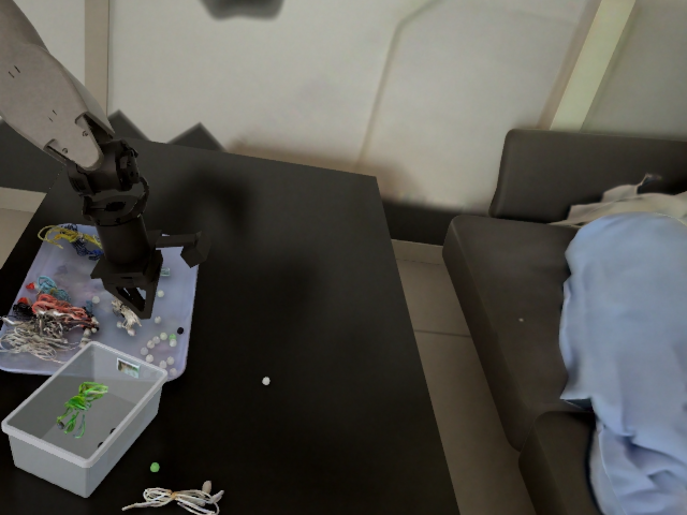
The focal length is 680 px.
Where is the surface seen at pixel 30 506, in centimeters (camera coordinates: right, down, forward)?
(-35.6, 28.4, 77.8)

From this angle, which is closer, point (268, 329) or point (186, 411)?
point (186, 411)

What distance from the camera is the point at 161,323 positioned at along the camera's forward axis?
107.6cm

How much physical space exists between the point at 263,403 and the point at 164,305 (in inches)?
10.13

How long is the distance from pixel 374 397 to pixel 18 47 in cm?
67.1

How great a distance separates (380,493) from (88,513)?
0.359 meters

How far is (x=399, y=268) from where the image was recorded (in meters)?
2.190

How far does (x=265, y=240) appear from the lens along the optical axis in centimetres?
133.9

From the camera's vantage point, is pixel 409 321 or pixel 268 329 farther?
pixel 409 321

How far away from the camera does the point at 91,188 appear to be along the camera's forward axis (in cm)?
79.4

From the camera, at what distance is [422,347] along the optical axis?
188.2cm

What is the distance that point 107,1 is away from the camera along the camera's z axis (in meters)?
1.712

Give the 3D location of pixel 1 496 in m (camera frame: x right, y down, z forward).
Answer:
(-0.391, 0.273, 0.781)

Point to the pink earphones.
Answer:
[77, 315]

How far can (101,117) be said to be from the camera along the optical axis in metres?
0.830

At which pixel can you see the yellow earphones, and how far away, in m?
(58,229), 1.142 m

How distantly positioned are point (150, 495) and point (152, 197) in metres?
0.723

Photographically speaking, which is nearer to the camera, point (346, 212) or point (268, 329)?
point (268, 329)

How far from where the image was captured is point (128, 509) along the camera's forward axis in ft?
2.627
